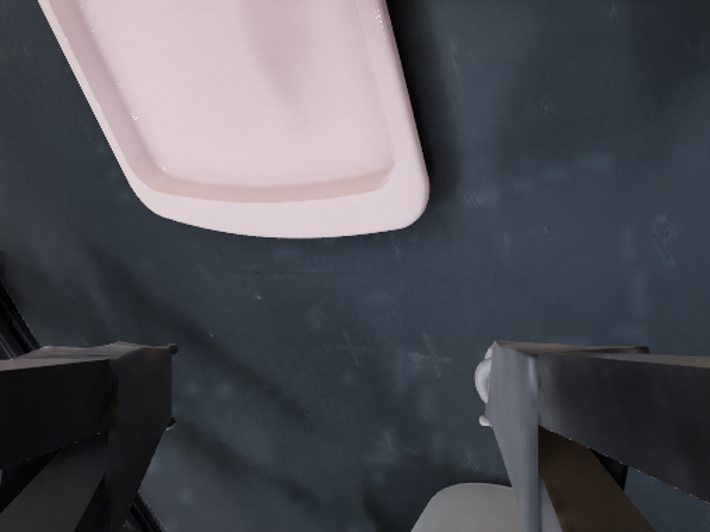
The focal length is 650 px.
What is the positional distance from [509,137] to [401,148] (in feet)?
0.09

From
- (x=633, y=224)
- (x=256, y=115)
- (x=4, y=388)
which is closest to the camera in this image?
(x=4, y=388)

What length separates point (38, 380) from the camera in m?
0.07

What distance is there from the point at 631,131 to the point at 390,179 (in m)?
0.06

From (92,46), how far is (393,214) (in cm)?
14.1

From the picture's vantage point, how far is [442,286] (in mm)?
206

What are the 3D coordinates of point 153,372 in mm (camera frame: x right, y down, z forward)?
(-32, 17, 103)

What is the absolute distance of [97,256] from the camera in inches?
13.97

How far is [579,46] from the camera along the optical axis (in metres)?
0.14

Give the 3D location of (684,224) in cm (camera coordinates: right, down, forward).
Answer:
(7.5, -1.0, 14.8)

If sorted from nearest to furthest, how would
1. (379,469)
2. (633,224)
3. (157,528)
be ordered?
1. (633,224)
2. (379,469)
3. (157,528)

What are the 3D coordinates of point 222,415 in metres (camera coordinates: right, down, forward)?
(-0.075, 0.085, 0.366)

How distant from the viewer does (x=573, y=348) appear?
0.288ft

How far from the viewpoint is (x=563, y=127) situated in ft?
0.50

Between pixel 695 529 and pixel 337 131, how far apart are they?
0.16m

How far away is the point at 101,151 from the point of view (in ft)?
0.96

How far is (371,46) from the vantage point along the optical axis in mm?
158

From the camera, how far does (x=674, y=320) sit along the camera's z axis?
0.533ft

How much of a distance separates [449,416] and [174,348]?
0.490 feet

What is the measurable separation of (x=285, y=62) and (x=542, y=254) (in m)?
0.09

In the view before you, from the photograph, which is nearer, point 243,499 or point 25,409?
point 25,409

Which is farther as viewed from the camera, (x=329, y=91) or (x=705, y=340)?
(x=329, y=91)

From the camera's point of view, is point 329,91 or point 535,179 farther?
point 329,91
